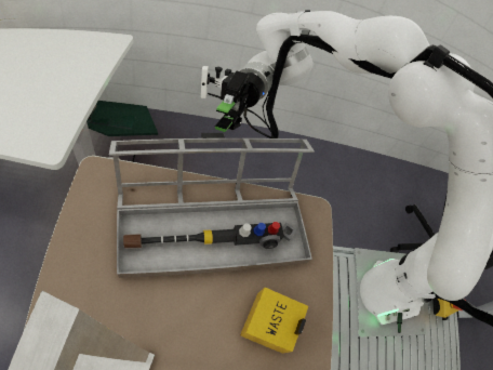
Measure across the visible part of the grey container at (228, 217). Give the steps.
Real span ≈ 26.5 cm
Edges: (210, 133), (219, 271)
Apparent span = √((219 - 210)² + (271 - 133)²) = 138 px
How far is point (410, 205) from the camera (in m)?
1.884
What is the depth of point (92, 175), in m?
0.692
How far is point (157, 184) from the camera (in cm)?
65.9
